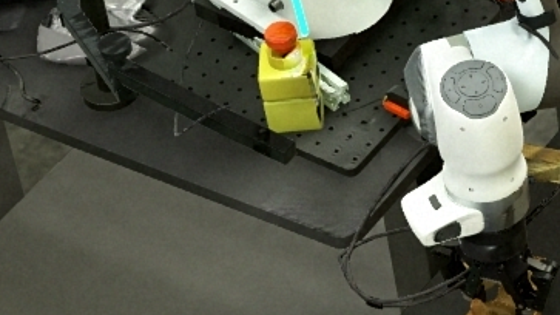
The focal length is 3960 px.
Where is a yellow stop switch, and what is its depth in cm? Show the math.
Location: (284, 87)
Edge pixels: (283, 21), (294, 131)
Size in the image = sqrt((294 - 283)**2 + (131 - 21)**2) = 111 px
Actual size ~ 12.7 cm
Distance from the camera = focal length * actual size / size in the image = 3960 * 12.7 / 111 = 453.1 cm
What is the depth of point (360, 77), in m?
4.476
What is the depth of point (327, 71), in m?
4.446
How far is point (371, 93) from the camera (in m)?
4.455
